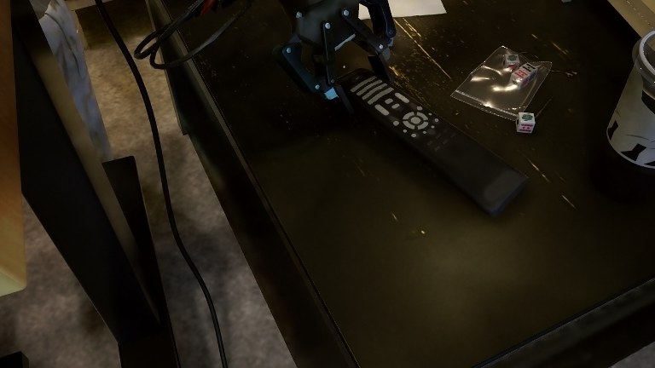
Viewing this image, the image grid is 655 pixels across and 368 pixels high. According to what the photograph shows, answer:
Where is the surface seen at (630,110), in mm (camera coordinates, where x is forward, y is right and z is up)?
(495, 261, 64)

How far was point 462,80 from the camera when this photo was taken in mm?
685

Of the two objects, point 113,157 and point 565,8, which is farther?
point 113,157

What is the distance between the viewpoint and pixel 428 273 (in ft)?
1.688

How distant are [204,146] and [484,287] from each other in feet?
2.413

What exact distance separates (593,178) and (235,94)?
1.304 feet

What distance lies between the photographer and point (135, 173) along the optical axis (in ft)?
3.098

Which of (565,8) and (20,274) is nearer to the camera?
(20,274)

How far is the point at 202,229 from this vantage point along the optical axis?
1023 millimetres

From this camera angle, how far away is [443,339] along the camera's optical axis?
474mm

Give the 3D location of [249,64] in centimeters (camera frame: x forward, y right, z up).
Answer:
(70.4, -9.6, 14.7)

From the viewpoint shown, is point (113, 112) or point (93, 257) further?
point (113, 112)

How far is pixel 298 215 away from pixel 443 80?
26.1cm

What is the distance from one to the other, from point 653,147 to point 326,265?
0.303 meters

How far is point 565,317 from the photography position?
0.487 metres

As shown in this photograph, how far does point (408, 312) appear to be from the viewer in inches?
19.30

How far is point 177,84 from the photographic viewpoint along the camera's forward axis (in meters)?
1.078
